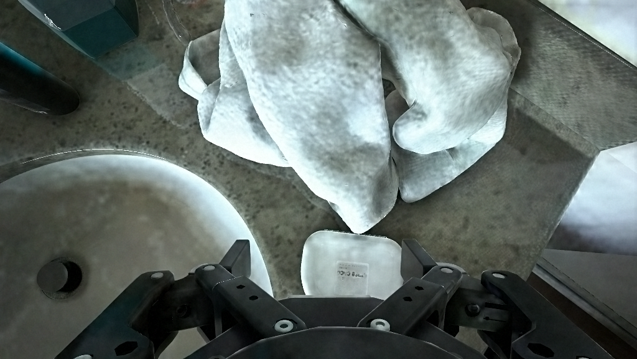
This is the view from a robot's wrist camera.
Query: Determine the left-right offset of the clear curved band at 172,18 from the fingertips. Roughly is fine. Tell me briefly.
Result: Maybe 0.14 metres to the left.
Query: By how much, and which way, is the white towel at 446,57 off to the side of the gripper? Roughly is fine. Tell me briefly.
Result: That's 0.07 metres to the right.
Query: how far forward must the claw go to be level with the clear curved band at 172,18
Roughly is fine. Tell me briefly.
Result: 0.12 metres.
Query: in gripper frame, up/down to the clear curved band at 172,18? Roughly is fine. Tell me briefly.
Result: Around 0.17 metres up, I think.
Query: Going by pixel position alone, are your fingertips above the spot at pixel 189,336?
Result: Yes.
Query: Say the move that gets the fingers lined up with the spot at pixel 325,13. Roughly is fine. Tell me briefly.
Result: That's 0.00 metres to the right and 0.15 metres up.
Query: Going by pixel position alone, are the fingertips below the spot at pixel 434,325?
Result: No.
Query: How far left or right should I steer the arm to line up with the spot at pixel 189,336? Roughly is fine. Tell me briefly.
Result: 0.16 metres to the left, roughly.
